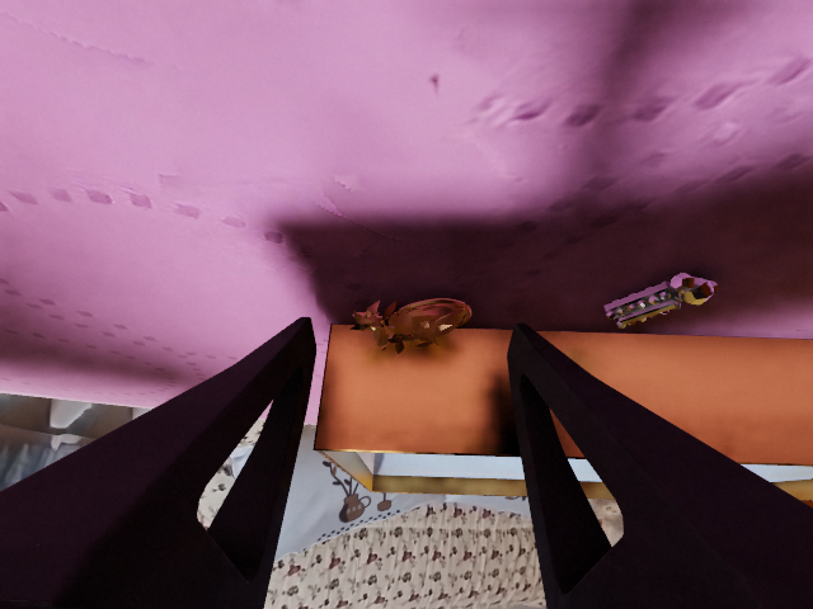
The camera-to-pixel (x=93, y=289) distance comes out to 0.11 m.
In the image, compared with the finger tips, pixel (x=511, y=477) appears lower.
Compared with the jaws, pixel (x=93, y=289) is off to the left.
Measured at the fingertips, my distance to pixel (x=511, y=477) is 0.26 m.
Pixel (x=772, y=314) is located 0.11 m from the end effector's fingertips.
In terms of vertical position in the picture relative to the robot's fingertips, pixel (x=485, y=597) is further down.
